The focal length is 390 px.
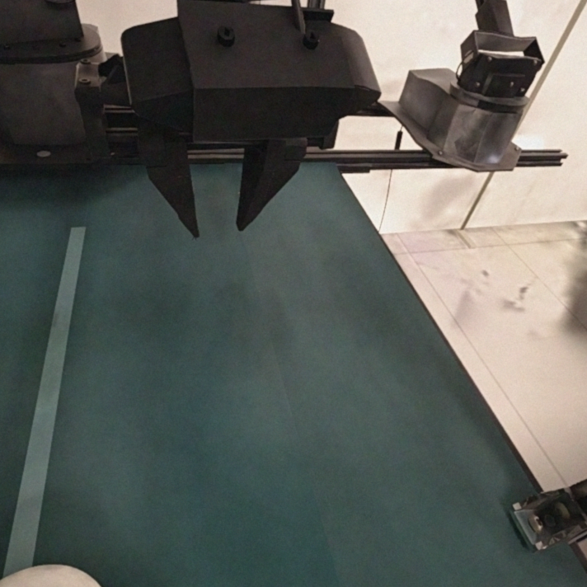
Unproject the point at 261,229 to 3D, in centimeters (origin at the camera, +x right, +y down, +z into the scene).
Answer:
(-3.2, -6.4, 38.9)

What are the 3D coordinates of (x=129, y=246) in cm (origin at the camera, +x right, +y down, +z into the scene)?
(-14.6, -4.2, 34.9)

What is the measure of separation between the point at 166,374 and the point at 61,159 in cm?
24.5

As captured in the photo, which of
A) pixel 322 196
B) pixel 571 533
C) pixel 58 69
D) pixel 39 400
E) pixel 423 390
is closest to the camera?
pixel 571 533

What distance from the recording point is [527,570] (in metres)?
0.21

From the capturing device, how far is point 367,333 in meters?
0.31

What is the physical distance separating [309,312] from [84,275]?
0.19 m

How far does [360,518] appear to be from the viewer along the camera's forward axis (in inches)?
8.50

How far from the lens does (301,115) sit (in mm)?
147

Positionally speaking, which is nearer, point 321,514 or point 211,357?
point 321,514

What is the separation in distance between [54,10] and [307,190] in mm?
287

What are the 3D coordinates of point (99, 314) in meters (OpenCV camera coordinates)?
(-0.146, 0.016, 0.293)

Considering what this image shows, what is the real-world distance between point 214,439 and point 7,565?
4.34 inches

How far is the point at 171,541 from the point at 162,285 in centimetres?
18.7

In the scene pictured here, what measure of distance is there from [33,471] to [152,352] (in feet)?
0.31

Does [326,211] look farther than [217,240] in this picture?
Yes

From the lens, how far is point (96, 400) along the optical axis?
0.25m

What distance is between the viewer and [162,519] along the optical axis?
0.672ft

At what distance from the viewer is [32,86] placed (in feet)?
1.14

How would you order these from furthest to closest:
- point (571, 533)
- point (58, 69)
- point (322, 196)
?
1. point (322, 196)
2. point (58, 69)
3. point (571, 533)

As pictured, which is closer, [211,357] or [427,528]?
[427,528]

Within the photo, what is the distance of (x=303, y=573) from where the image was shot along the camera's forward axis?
19.5 cm

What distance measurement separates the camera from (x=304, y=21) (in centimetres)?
14.3
